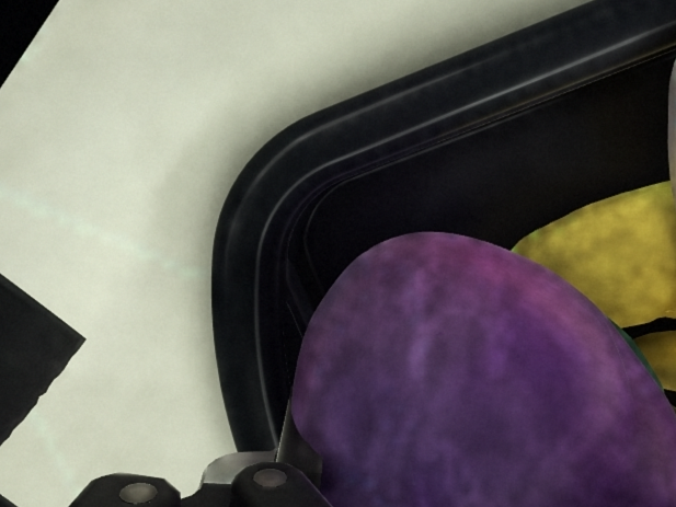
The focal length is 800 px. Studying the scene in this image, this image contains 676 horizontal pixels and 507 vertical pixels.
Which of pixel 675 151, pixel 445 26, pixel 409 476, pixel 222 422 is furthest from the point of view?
pixel 222 422

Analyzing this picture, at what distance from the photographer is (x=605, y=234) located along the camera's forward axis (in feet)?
0.521

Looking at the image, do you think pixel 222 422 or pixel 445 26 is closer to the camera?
pixel 445 26

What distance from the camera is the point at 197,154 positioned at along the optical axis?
0.624 ft

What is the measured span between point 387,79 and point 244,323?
6.5cm

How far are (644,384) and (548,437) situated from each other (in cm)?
2.6

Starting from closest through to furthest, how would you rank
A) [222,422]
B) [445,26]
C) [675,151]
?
1. [675,151]
2. [445,26]
3. [222,422]

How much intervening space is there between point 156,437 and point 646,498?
5.11 inches

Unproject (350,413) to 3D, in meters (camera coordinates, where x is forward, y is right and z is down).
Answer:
(0.124, 0.002, 0.025)

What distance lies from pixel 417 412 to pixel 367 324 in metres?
0.017

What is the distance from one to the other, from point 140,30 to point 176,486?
11.6 cm

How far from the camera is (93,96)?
0.188 m

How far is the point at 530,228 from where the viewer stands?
18.9 centimetres

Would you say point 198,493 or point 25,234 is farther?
point 25,234

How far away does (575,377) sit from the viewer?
0.389ft

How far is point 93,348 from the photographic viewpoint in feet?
0.664

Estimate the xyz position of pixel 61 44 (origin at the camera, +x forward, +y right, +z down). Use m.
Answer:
(0.185, -0.064, -0.048)

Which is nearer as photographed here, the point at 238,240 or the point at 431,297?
the point at 431,297

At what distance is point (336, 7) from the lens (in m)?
0.182

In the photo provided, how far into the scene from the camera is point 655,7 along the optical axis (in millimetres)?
151

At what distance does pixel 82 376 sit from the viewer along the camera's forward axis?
0.204 m

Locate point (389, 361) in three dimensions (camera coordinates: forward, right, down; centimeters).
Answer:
(12.1, 0.8, 1.6)
